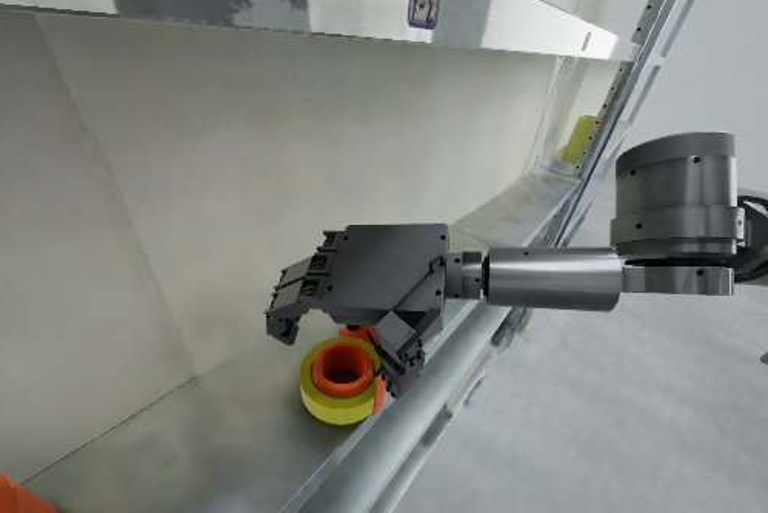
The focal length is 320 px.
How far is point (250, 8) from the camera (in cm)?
10.1
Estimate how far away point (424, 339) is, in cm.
23.4
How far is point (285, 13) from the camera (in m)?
0.11
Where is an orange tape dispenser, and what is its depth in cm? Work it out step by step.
Position in the image: (359, 361)
Endpoints: (312, 369), (372, 369)
Span in pixels = 372 − 312 = 60 px
Actual span ≈ 7.1 cm
Distance from the camera = focal length × actual span / span in pixels = 320 × 7.1 / 60 = 37.9 cm
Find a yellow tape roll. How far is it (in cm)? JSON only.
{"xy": [342, 410], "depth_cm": 34.5}
